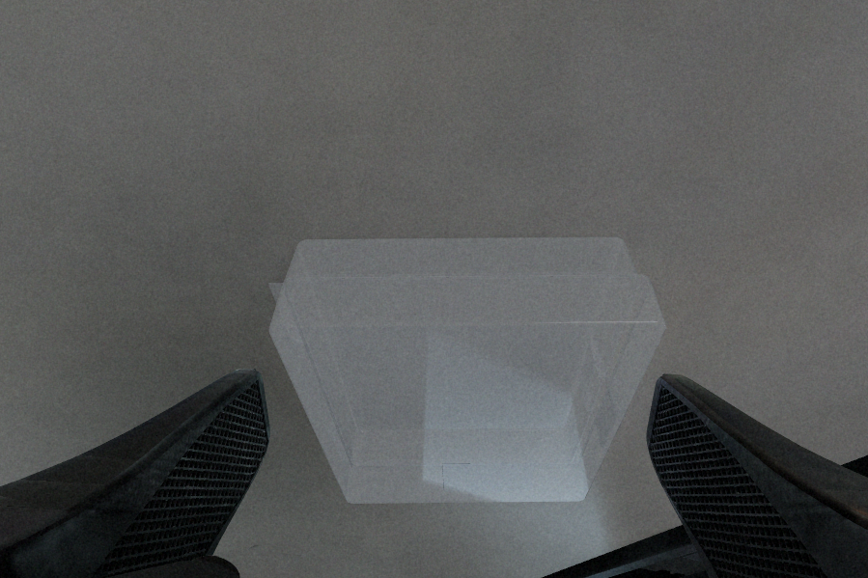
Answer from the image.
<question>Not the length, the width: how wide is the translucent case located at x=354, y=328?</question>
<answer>About 8.9 centimetres</answer>
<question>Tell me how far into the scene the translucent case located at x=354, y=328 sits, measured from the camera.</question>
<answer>About 10.9 centimetres</answer>
